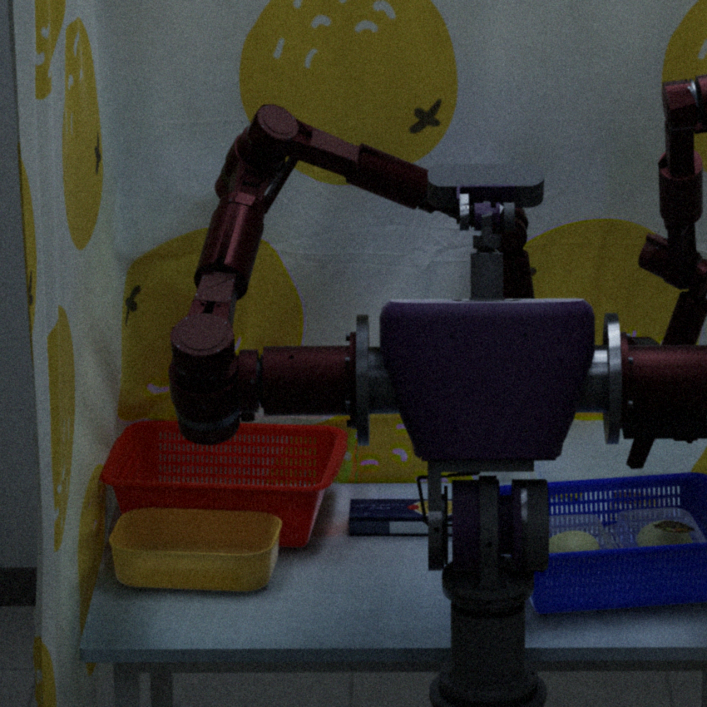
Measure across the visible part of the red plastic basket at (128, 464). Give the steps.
Real size ≈ 34.3 cm
Opposite edges: (99, 479), (328, 486)
Size in pixels = sqrt((328 - 99)^2 + (486 - 479)^2) = 229 px
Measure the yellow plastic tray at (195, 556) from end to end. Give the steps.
Real size ≈ 24.1 cm
Opposite edges: (111, 545), (277, 552)
Size in pixels = sqrt((277 - 111)^2 + (552 - 545)^2) = 166 px
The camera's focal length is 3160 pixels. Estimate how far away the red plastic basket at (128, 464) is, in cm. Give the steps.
Distance from the camera = focal length * real size / size in pixels = 3160 * 34.3 / 229 = 473.3 cm
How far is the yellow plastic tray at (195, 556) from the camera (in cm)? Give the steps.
Distance from the camera = focal length * real size / size in pixels = 3160 * 24.1 / 166 = 458.8 cm
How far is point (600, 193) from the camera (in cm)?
480.3
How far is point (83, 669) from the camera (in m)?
4.641
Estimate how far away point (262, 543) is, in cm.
470.4
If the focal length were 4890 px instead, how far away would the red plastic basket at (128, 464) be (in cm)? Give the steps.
Distance from the camera = focal length * real size / size in pixels = 4890 * 34.3 / 229 = 732.4 cm
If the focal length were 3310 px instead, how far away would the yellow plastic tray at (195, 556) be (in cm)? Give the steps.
Distance from the camera = focal length * real size / size in pixels = 3310 * 24.1 / 166 = 480.5 cm
